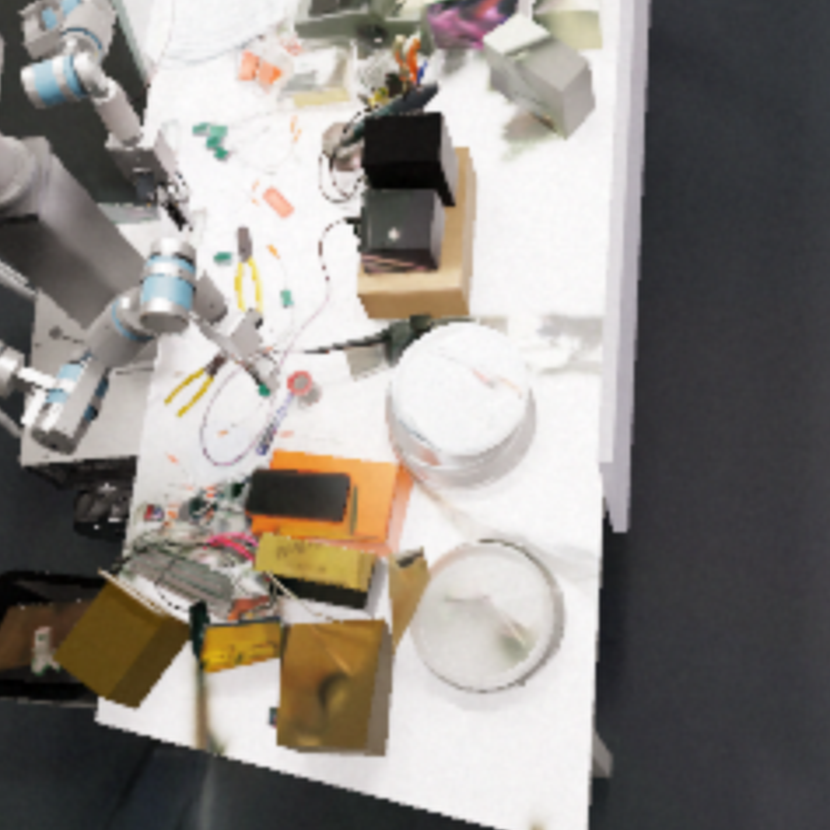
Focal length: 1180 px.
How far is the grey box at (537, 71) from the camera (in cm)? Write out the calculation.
Actual size ~ 21.5 cm
Opposite edges: (487, 35), (593, 111)
Size in pixels = sqrt((593 - 487)**2 + (111 - 35)**2) = 130 px
Depth = focal length * actual size / size in pixels = 1180 * 21.5 / 130 = 195.2 cm
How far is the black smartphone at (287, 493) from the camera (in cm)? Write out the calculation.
Actual size ~ 15.7 cm
Opposite edges: (249, 490), (346, 499)
Size in pixels = sqrt((346 - 249)**2 + (499 - 490)**2) = 97 px
Depth = focal length * actual size / size in pixels = 1180 * 15.7 / 97 = 191.0 cm
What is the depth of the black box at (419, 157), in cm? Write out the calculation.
Actual size ~ 14.5 cm
Opposite edges: (360, 157), (455, 157)
Size in pixels = 455 - 360 = 95 px
Depth = focal length * actual size / size in pixels = 1180 * 14.5 / 95 = 180.1 cm
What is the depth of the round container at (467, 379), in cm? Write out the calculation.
Actual size ~ 20.9 cm
Opposite edges: (393, 388), (527, 388)
Size in pixels = 527 - 393 = 134 px
Depth = focal length * actual size / size in pixels = 1180 * 20.9 / 134 = 184.0 cm
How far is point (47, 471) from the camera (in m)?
2.539
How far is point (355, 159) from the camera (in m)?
2.033
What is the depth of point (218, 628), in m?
1.775
